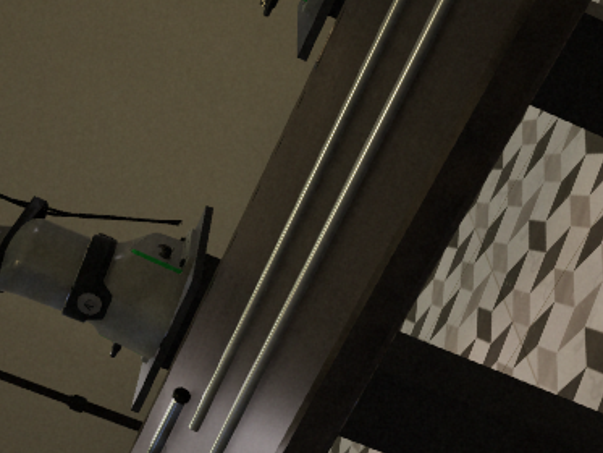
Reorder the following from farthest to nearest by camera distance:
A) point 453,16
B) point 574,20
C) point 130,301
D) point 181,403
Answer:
point 130,301
point 181,403
point 453,16
point 574,20

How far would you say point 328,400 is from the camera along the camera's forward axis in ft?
2.081

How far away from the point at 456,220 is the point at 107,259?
938mm

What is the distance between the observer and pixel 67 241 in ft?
4.761

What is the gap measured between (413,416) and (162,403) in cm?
45.5

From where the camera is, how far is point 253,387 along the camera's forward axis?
2.596ft

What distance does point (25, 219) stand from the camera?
148.0 centimetres

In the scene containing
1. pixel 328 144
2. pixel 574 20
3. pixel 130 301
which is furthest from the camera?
pixel 130 301

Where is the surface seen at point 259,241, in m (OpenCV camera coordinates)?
(-0.041, 0.015, 1.043)

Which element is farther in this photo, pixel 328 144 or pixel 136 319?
pixel 136 319

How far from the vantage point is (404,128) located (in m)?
0.676

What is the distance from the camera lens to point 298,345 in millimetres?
722

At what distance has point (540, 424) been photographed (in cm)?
160.1

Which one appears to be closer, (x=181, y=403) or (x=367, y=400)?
(x=181, y=403)

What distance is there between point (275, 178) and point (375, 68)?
0.948 feet

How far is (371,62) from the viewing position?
0.834 metres

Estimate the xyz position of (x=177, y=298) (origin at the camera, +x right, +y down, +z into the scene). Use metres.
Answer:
(-0.168, 0.097, 1.454)

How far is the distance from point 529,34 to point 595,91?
0.854 m

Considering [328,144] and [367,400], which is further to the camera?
[367,400]

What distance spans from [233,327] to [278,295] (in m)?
0.154

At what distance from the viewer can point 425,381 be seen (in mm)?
1561

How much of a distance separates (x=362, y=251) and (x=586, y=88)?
0.782 meters

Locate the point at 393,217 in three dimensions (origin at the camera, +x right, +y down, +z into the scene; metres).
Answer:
(0.053, -0.005, 0.621)
